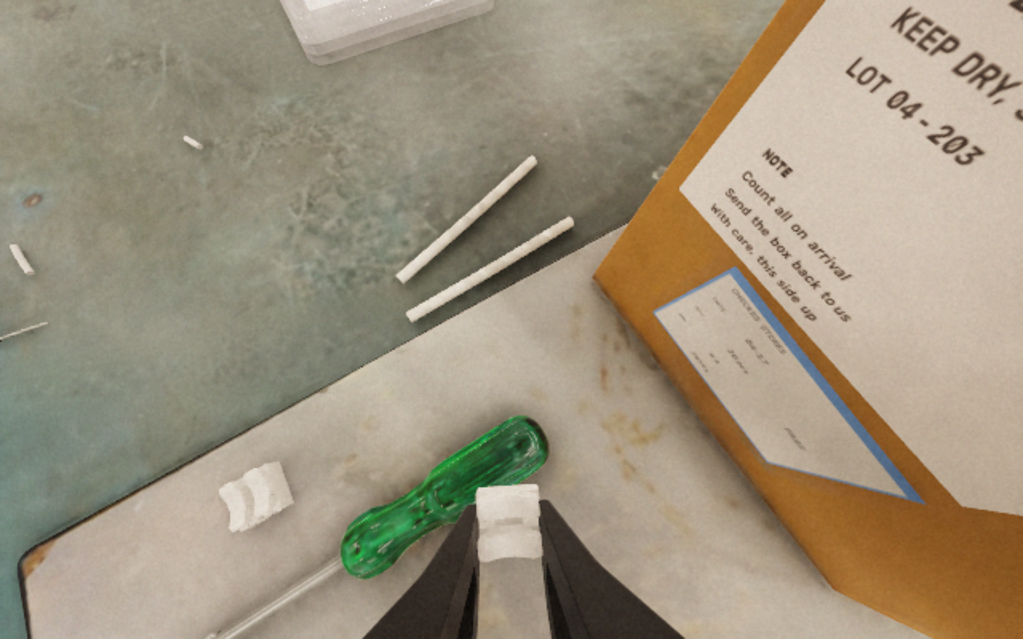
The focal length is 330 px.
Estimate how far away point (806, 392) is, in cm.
9.5
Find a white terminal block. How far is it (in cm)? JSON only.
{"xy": [517, 510], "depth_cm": 9.5}
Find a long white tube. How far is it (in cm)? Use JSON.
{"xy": [445, 240], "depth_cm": 17.7}
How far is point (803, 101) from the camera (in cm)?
6.5
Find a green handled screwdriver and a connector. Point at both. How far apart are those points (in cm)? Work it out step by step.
Green handled screwdriver: pixel (529, 444), depth ≈ 12.8 cm
Connector: pixel (258, 488), depth ≈ 13.2 cm
Difference in the image plane ≈ 11.1 cm
Depth difference = 13.2 − 12.8 = 0.4 cm
Straight-line distance = √(difference in the image plane² + depth difference²) = √(11.1² + 0.4²) = 11.1 cm
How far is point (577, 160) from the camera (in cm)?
20.2
